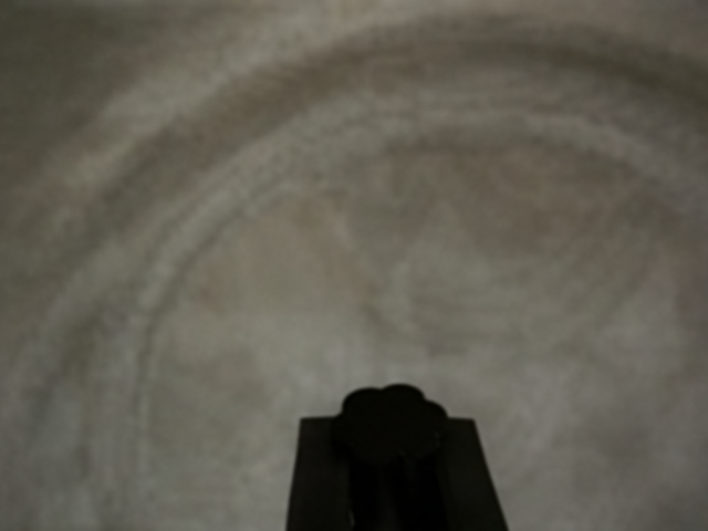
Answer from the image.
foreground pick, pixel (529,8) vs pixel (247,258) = pixel (529,8)
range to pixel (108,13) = 4.0 inches
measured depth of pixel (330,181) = 7.0 inches
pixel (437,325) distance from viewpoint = 7.4 inches
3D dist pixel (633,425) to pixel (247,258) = 3.8 inches
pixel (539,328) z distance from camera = 7.4 inches
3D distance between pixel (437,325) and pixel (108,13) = 4.3 inches
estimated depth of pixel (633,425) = 7.7 inches
